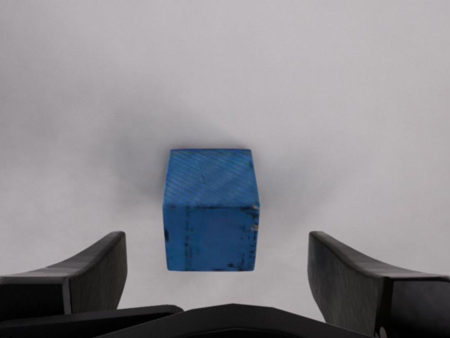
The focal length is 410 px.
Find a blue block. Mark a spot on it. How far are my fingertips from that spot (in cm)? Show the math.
Where the fingertips would meet: pixel (216, 255), depth ≈ 18.2 cm
Blue block: pixel (216, 227), depth ≈ 21.0 cm
Ahead = object depth − fingertip depth = 21.0 − 18.2 = 2.8 cm
Right of the fingertips ≈ 0.1 cm
Down from the fingertips ≈ -0.6 cm
Total distance = √(ahead² + right² + down²) = √(2.8² + 0.1² + (-0.6)²) = 2.9 cm
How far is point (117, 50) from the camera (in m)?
0.213
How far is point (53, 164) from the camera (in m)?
0.253
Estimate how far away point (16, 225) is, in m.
0.281
